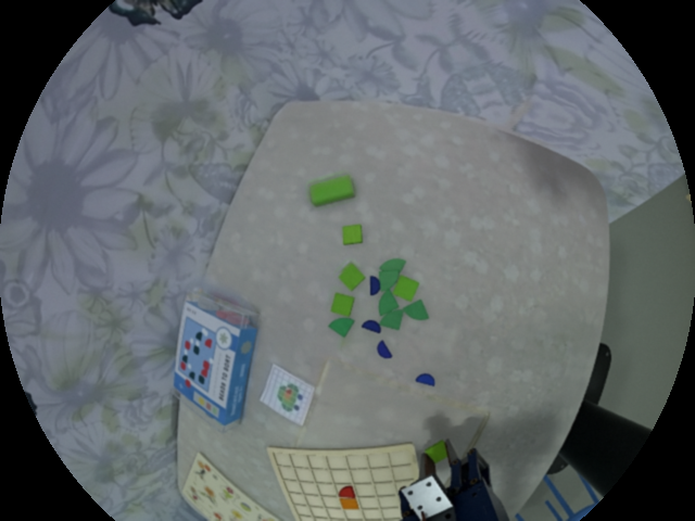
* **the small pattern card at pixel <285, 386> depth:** 30 cm
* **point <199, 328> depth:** 31 cm
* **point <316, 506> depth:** 24 cm
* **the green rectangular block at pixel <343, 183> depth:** 33 cm
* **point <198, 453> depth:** 30 cm
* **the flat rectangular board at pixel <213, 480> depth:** 28 cm
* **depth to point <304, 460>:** 26 cm
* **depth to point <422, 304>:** 28 cm
